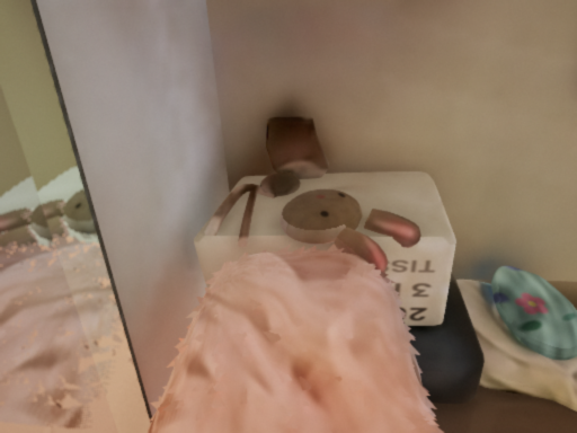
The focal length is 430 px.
As seen in the photo, which lies farther from the camera: the spot at column 33, row 159 or the spot at column 482, row 307? spot at column 482, row 307
Which has the larger distance to the camera, the spot at column 327, row 350 or the spot at column 518, row 336? spot at column 518, row 336
Based on this photo, what's the distance between the spot at column 287, row 117 and the spot at column 285, row 323? (in meters) 0.194
Could you estimate how far the spot at column 402, row 327 is from the camera? (in meters) 0.212
